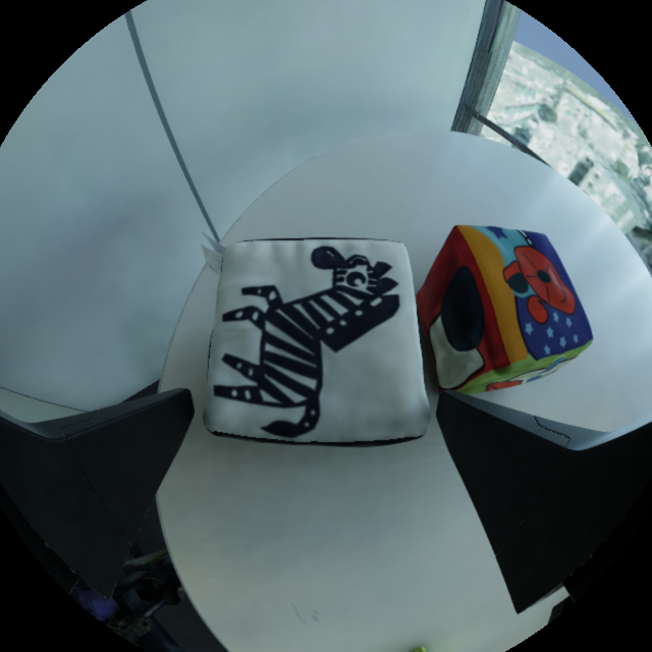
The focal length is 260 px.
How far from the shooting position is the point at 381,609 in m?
0.094

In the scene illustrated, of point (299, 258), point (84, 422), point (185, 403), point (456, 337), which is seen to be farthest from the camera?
point (456, 337)

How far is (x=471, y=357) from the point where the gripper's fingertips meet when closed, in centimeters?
8.2

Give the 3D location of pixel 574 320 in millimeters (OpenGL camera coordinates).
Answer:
(128, 3, -88)

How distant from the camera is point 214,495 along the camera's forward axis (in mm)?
128

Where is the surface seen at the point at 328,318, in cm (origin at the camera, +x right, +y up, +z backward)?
(0.1, 0.3, -8.6)

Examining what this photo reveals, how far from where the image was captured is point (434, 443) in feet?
0.468

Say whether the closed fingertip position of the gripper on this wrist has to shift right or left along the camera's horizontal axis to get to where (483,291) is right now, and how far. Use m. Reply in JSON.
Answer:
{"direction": "right", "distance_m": 0.072}

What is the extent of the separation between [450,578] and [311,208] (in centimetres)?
32.4

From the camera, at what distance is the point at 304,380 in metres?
0.079

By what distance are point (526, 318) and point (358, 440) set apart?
0.087 meters

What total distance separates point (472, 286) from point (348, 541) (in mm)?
160

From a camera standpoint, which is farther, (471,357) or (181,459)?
(181,459)

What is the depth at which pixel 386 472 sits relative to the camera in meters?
0.137

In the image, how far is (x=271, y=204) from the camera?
22.1cm

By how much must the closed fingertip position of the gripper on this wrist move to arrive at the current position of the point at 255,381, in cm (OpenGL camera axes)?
(-1.8, 1.0, 0.2)

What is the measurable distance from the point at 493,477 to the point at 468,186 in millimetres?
311

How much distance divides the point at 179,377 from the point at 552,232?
432 mm

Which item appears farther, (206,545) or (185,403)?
(206,545)

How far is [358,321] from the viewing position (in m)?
0.086

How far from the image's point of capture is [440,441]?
143mm

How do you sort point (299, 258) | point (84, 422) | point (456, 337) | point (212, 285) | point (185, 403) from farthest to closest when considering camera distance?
point (212, 285) → point (456, 337) → point (299, 258) → point (185, 403) → point (84, 422)

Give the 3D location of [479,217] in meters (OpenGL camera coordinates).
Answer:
(0.163, 0.115, -0.222)

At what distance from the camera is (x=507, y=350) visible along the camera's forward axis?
0.275 ft

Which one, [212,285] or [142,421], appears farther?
[212,285]

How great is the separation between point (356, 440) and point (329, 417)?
12mm

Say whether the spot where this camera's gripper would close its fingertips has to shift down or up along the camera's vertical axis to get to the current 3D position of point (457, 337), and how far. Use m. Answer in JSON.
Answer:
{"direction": "up", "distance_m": 0.022}
